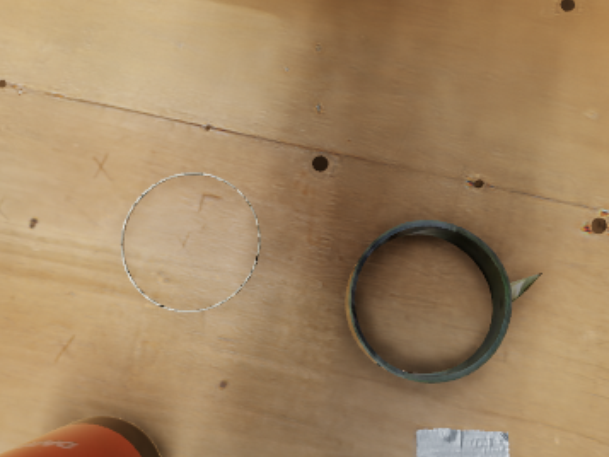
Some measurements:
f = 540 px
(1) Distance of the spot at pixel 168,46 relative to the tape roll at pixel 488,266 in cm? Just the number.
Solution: 22.5
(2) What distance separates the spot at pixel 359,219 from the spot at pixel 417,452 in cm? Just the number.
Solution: 12.9
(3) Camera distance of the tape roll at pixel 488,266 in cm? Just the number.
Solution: 27.9
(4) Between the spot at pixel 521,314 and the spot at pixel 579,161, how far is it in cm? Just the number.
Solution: 9.3
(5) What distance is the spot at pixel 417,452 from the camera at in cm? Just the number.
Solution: 28.4
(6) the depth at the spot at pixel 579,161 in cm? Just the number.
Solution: 29.5
